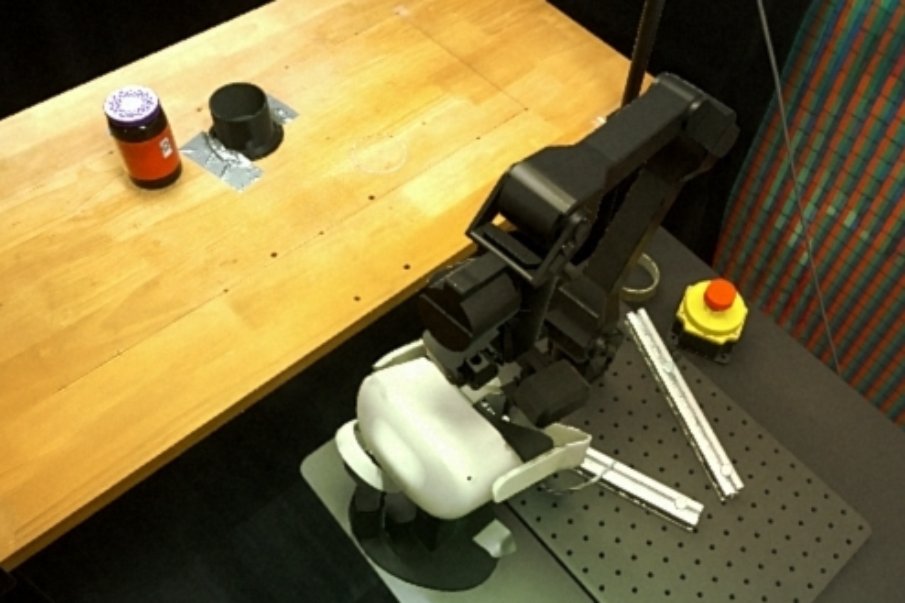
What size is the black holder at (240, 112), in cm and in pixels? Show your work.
Physical size ≈ 11.0 cm
Opposite edges: (246, 82), (246, 158)
Size in pixels = 158 − 82 = 76 px
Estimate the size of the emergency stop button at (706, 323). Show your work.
Physical size ≈ 10.7 cm
Opposite edges: (695, 353), (724, 280)
Size in pixels = √((724 − 695)² + (353 − 280)²) = 79 px
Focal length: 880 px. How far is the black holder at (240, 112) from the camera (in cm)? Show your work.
Depth = focal length × physical size / size in pixels = 880 × 11.0 / 76 = 127.4 cm
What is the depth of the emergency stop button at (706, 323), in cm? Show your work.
Depth = focal length × physical size / size in pixels = 880 × 10.7 / 79 = 119.2 cm
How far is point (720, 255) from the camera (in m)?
1.954
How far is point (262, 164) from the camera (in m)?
1.253
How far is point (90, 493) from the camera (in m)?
0.946
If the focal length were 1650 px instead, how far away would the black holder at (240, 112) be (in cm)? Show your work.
Depth = focal length × physical size / size in pixels = 1650 × 11.0 / 76 = 238.8 cm
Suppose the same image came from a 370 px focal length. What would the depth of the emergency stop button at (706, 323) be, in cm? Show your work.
Depth = focal length × physical size / size in pixels = 370 × 10.7 / 79 = 50.1 cm
